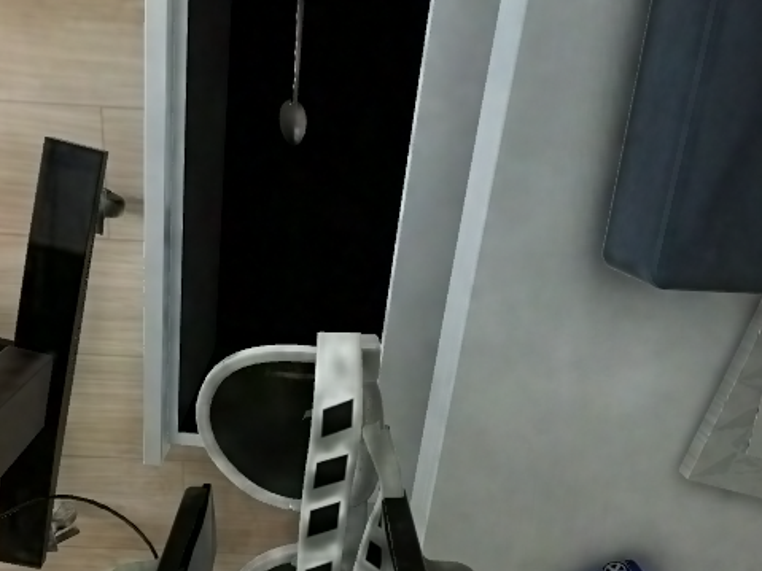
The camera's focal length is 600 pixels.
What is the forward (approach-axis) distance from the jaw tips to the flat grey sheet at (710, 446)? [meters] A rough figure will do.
approx. 0.08 meters
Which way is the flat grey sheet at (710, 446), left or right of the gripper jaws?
right
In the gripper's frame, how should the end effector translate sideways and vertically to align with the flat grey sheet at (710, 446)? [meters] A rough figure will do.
right by 0.17 meters, down by 0.03 meters
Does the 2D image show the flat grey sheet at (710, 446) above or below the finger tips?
above
